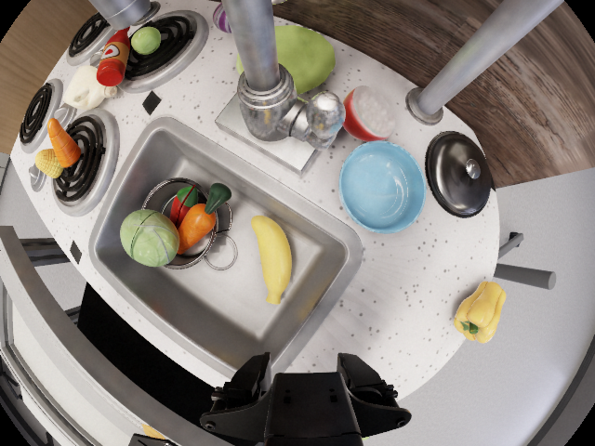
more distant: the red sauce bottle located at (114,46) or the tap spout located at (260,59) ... The red sauce bottle.
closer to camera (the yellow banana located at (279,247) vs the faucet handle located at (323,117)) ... The faucet handle.
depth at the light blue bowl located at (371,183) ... 0.205 meters.
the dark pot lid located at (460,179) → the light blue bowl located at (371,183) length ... 0.095 meters.
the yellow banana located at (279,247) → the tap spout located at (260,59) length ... 0.175 meters.
